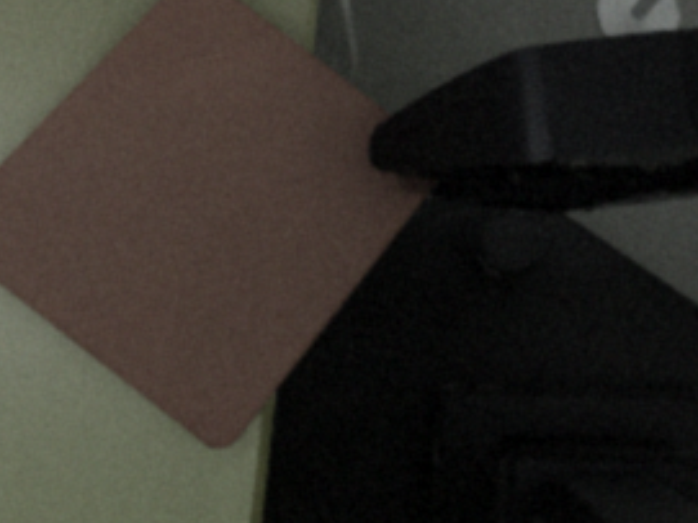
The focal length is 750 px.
### distance from the brown card seen at x=261, y=204 to the point at x=142, y=168? Use centimeters. A rough figure will do.
3 centimetres

### What's the z-distance of the point at x=142, y=168 from the camera? Use centimeters. A rough figure will do.
22 centimetres

### Which of these is closer to the viewer: the point at x=302, y=398 or the brown card seen at x=261, y=204?
The brown card seen at x=261, y=204

### What's the camera's distance to the point at x=449, y=184? Use centimeters. A rough figure will do.
23 centimetres

### Need the farther of the point at x=544, y=29 and the point at x=83, y=142 from the camera.
The point at x=544, y=29

### Please compute the straight-line distance between the point at x=21, y=256 and the point at x=302, y=398. Use centimeters. A rough figure will do.
45 centimetres

### In this picture, how far from the camera is the point at x=21, y=256? Use centimeters. A rough figure will do.
22 centimetres

### What's the camera's distance to the point at x=204, y=181? Use centimeters. A rough figure will do.
22 centimetres

